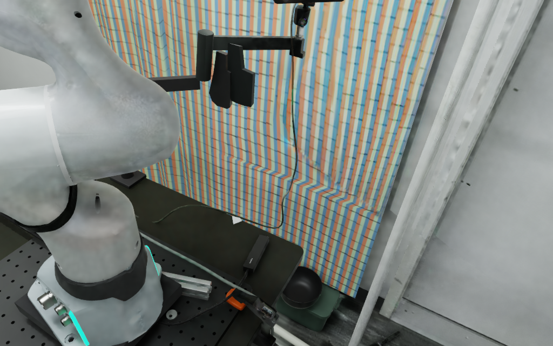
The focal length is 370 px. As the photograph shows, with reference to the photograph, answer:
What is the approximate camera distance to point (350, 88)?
112.6 cm

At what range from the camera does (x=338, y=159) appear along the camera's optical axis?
1.281 meters

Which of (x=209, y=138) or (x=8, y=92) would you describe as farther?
(x=209, y=138)

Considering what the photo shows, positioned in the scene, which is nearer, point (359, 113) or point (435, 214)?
point (359, 113)

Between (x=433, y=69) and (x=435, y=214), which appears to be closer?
(x=433, y=69)

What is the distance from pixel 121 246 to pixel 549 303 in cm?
159.5

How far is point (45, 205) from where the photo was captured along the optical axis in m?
0.399

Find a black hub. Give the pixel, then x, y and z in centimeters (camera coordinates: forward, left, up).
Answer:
[257,246], at (79.4, 4.0, -15.6)

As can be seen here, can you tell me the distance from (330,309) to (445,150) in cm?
79.7

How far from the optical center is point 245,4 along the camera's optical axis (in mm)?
1153

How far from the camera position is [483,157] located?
49.28 inches

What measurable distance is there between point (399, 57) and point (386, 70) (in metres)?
0.049

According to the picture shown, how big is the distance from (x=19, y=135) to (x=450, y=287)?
1682 millimetres

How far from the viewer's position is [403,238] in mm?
1432

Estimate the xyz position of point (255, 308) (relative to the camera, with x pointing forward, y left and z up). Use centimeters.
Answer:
(64.5, 3.6, -23.5)

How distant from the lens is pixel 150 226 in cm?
83.9

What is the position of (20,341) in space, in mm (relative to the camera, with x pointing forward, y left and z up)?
(607, 418, -274)

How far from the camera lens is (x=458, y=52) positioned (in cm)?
101.5
